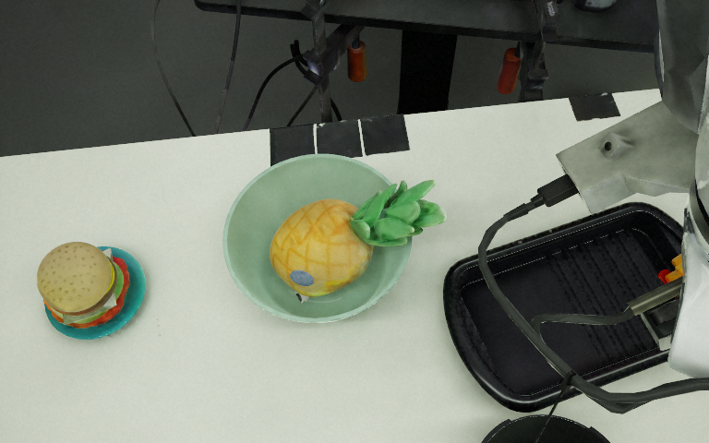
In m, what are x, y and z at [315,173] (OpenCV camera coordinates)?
(-0.038, -0.046, 0.670)

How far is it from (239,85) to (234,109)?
0.078 meters

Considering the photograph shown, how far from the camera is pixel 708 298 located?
0.336 m

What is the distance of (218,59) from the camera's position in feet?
6.120

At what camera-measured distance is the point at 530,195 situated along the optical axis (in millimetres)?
732

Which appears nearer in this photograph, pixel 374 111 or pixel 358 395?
pixel 358 395

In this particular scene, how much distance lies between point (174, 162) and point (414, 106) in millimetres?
433

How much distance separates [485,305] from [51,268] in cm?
40.2

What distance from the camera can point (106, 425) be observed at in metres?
0.631

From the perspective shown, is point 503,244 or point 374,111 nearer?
point 503,244

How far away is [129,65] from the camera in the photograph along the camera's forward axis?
1.866m

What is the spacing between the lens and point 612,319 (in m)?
0.398

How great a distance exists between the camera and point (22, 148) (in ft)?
5.730

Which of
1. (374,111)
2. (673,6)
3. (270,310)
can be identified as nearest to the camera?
(673,6)

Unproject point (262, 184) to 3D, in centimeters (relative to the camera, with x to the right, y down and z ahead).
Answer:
(-8.6, -3.5, 65.4)

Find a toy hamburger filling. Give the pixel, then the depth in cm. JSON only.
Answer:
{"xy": [66, 317], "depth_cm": 64.8}

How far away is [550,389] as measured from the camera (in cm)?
60.0

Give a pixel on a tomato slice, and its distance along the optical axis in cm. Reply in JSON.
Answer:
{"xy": [123, 294], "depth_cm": 66.6}

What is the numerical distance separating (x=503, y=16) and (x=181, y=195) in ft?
1.361
